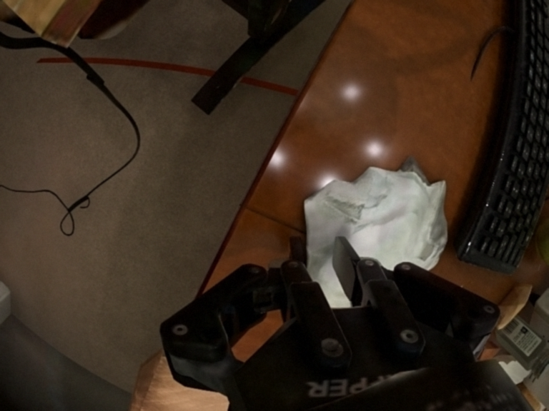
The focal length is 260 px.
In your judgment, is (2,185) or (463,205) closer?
(463,205)

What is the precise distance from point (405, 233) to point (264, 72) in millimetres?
837

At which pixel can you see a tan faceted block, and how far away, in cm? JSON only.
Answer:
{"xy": [518, 293], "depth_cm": 21.7}

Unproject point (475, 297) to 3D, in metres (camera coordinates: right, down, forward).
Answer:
(0.087, 0.040, 0.085)

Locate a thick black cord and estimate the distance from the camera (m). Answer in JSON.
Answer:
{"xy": [42, 43], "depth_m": 0.114}

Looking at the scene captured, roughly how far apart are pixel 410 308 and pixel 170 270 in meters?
1.058

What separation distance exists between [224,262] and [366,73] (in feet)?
0.542

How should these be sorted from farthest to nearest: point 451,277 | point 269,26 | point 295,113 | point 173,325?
point 269,26, point 451,277, point 295,113, point 173,325

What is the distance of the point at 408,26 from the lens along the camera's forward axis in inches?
5.71

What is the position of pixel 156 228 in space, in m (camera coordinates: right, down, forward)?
(-0.465, 0.092, 0.962)

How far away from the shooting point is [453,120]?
16.8 centimetres

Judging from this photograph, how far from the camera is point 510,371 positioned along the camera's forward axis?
0.891 ft

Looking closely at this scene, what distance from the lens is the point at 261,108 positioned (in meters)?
0.879

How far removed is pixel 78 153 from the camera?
2.759 feet

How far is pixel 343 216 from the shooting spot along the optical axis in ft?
0.569

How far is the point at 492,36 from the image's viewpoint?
14.1cm

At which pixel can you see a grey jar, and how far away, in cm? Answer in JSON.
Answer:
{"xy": [520, 346], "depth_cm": 20.2}

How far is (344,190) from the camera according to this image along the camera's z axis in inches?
6.70

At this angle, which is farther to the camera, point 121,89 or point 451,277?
point 121,89

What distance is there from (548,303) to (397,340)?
1.300ft
